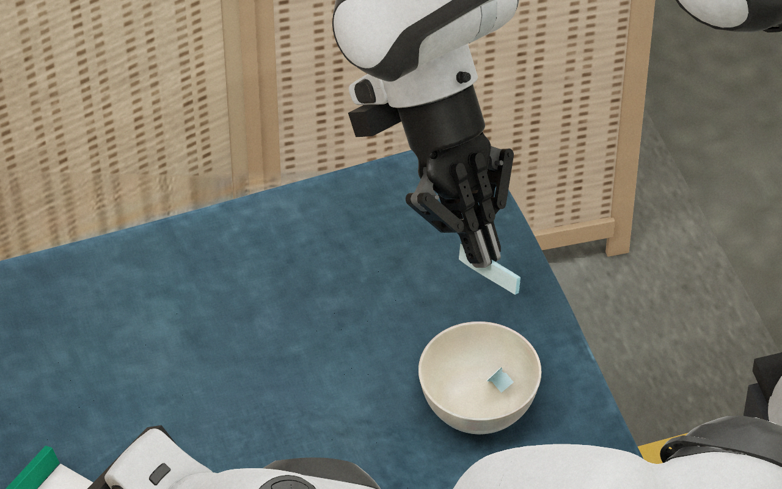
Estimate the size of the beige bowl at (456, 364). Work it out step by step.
Physical span ≈ 12.0 cm
Edges: (424, 349), (531, 403)
Apparent span = √((531 - 424)² + (403 - 349)²) = 120 px
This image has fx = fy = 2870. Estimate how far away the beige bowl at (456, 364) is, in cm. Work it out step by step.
Depth = focal length × physical span / apparent span = 2870 × 12.0 / 120 = 287.0 cm
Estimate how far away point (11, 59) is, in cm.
314.0
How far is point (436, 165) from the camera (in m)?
2.697
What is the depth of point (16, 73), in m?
3.161
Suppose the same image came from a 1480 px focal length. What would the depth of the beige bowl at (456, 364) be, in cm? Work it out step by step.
Depth = focal length × physical span / apparent span = 1480 × 12.0 / 120 = 148.0 cm
